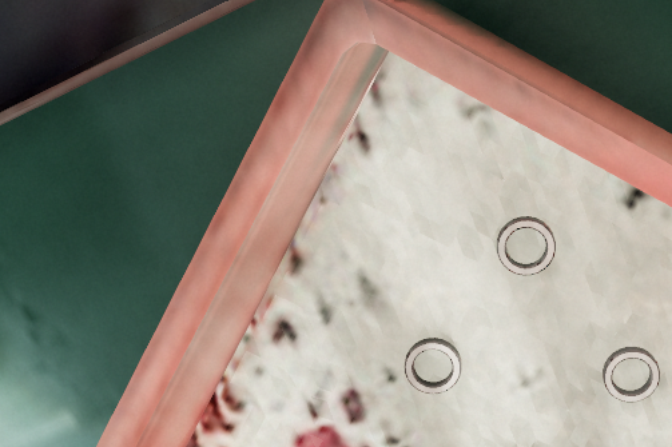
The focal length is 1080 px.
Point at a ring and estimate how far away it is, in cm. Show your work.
Position in the image: (653, 380)
Opposite edges: (602, 374), (659, 374)
Size in pixels = 659 - 602 = 57 px
True size ≈ 1.1 cm
Depth = focal length × true size / size in pixels = 1080 × 1.1 / 57 = 20.8 cm
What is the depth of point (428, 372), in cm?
21.3
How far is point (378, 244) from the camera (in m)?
0.206
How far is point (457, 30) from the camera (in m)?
0.168
